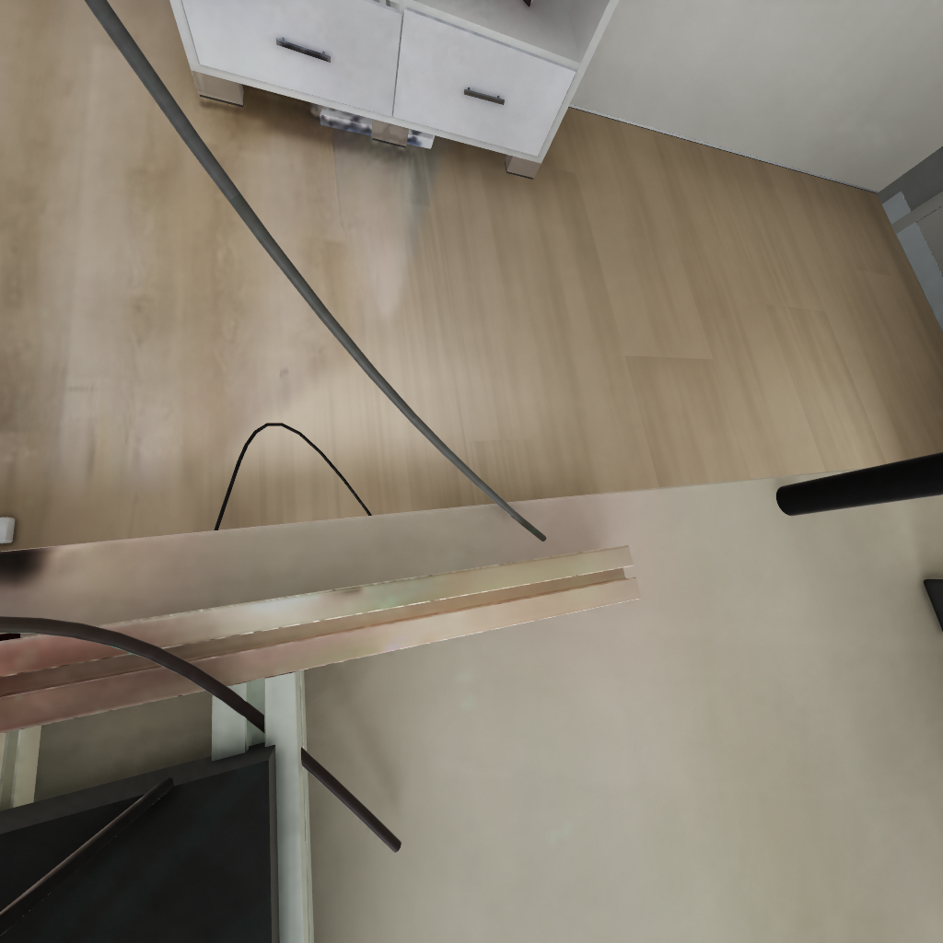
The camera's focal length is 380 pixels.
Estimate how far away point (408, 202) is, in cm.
129.6
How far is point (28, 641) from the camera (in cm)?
17.2
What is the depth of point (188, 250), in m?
1.02
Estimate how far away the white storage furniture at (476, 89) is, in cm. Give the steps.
Actual span ~ 53.1 cm
Edges: (398, 61), (554, 118)
Apparent span = sqrt((554 - 398)**2 + (118 - 61)**2) = 166 px
Distance from the camera = focal length * actual span / apparent span = 380 * 53.1 / 166 = 121.6 cm
